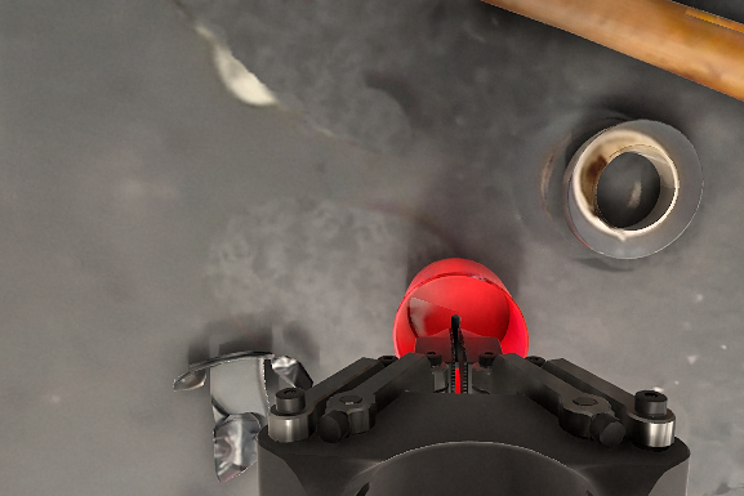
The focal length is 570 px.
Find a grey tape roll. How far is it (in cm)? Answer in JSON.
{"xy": [575, 200], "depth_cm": 25.0}
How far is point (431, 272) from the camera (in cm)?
24.7
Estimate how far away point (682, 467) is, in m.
0.12
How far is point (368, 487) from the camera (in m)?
0.10
